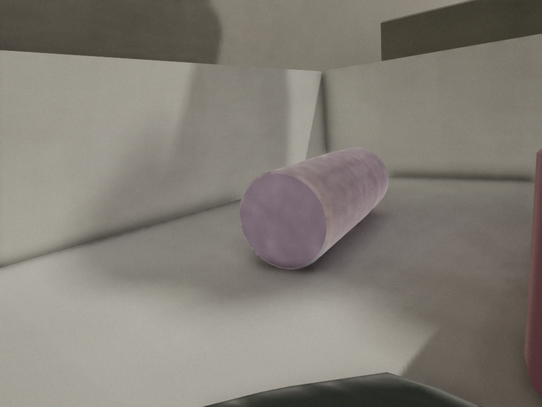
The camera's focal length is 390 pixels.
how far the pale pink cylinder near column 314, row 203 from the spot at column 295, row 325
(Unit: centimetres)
4.5
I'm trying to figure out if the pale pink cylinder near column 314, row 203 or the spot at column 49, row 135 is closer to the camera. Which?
pale pink cylinder near column 314, row 203
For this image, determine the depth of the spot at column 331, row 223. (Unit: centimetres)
13.7
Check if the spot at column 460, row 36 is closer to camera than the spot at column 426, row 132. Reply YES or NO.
NO.
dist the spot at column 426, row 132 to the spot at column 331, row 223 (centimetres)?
21.0
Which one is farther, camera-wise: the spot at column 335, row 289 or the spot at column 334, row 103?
spot at column 334, row 103
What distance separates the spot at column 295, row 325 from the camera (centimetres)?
10.8
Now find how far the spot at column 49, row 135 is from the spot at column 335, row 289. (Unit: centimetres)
15.6
